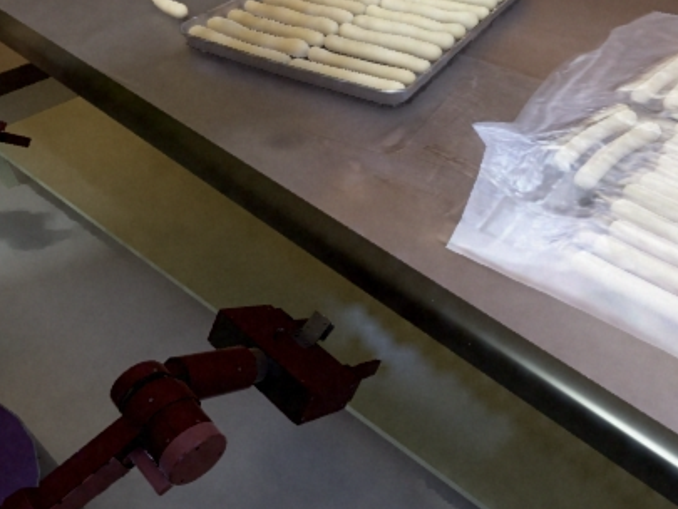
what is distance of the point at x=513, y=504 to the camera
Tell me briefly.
I'd say 1099 mm.
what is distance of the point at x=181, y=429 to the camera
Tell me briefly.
I'd say 482 mm.
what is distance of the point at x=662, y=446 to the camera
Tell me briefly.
I'd say 490 mm.
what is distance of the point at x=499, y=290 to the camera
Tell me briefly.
I'd say 630 mm.
